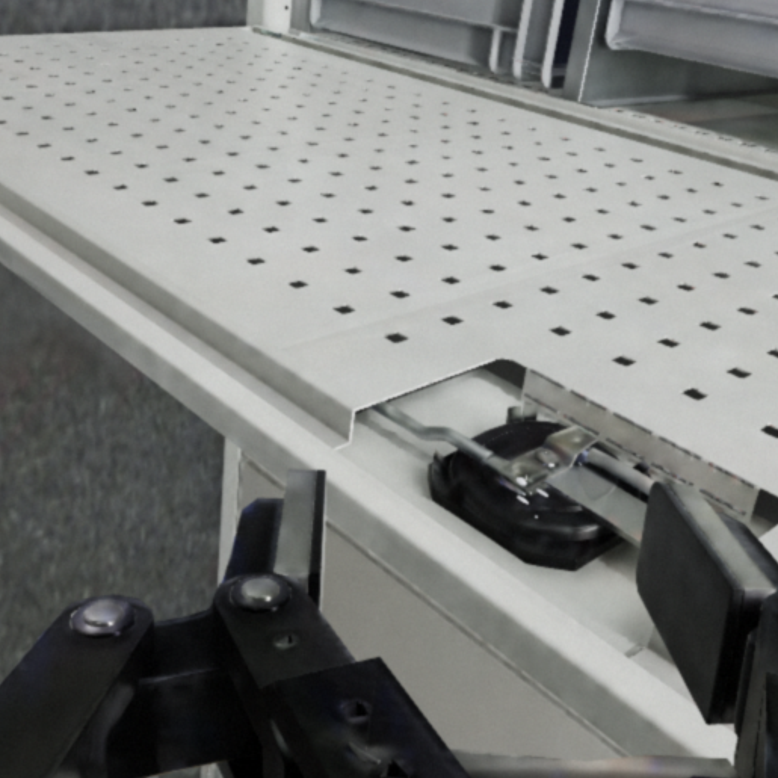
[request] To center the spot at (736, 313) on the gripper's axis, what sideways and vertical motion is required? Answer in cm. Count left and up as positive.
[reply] -18.4, -5.9
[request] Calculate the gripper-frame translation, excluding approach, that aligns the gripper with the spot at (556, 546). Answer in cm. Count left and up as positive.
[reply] -4.9, -8.8
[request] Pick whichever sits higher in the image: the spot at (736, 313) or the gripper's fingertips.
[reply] the spot at (736, 313)
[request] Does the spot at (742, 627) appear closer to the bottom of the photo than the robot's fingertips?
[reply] yes
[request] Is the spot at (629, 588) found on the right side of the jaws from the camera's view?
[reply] yes
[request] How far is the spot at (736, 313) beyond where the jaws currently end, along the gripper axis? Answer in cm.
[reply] 34.5
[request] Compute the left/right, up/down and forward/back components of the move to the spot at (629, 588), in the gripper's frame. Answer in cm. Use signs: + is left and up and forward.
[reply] -7.2, -9.8, 13.5
